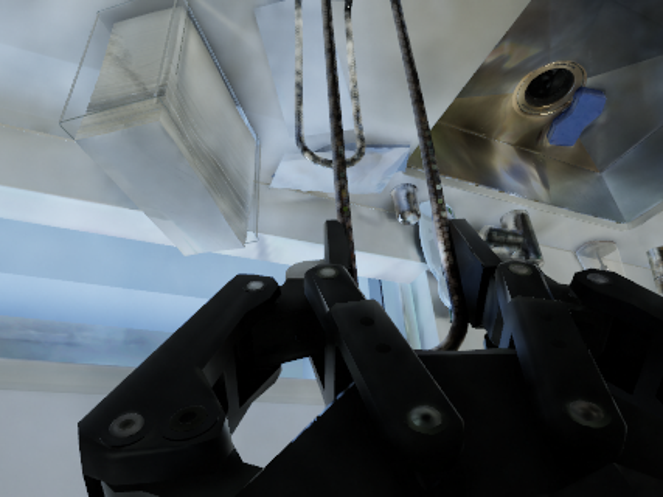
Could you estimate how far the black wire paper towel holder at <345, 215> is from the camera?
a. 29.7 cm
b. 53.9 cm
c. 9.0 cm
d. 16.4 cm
d

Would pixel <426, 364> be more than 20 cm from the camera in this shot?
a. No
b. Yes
a

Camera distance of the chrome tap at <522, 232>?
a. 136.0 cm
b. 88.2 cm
b

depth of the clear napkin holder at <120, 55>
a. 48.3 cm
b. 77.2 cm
a

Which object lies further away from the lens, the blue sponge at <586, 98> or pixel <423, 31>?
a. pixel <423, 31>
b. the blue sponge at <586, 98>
b

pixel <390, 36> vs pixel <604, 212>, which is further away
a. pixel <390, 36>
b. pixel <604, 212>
b

